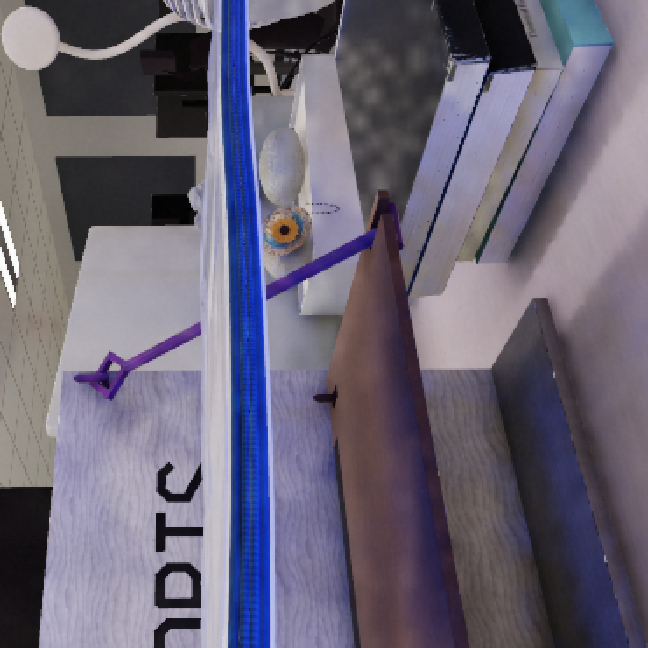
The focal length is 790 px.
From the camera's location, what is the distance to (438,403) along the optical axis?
60.1cm

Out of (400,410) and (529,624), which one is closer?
(400,410)

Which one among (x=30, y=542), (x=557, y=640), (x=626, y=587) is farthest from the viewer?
(x=30, y=542)

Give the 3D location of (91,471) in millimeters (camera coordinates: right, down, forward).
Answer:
(-162, 103, 526)

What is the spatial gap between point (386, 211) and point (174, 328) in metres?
0.605

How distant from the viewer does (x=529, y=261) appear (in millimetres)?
593

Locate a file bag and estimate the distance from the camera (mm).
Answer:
[233, 389], 163 mm

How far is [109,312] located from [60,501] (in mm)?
552

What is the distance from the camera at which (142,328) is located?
1010mm

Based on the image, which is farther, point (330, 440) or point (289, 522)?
point (330, 440)

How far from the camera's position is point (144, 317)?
3.381ft

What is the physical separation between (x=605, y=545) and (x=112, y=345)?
673 mm

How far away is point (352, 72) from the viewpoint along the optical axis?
0.704m

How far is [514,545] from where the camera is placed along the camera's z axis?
0.541 m

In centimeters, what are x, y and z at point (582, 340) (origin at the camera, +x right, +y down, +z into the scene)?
(15.4, 1.3, 51.4)

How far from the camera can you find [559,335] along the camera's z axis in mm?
543

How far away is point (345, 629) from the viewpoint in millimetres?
488

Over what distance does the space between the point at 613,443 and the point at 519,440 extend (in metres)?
0.103

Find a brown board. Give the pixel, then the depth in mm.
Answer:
(431, 631), 333 mm
